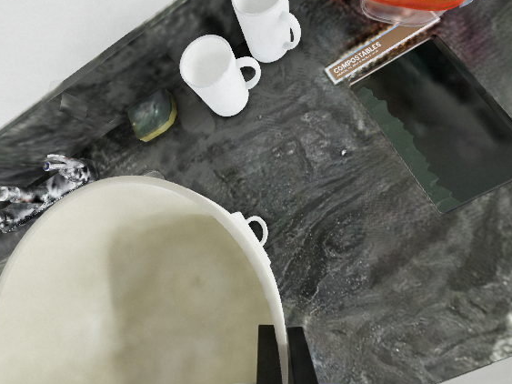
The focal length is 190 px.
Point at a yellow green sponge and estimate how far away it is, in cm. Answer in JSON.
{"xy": [156, 116], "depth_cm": 35.3}
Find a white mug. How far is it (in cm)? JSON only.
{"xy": [215, 72], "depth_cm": 32.5}
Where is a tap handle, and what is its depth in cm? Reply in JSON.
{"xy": [46, 167], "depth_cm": 32.9}
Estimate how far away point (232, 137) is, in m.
0.339
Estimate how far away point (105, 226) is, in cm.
12.3
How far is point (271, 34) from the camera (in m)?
0.284
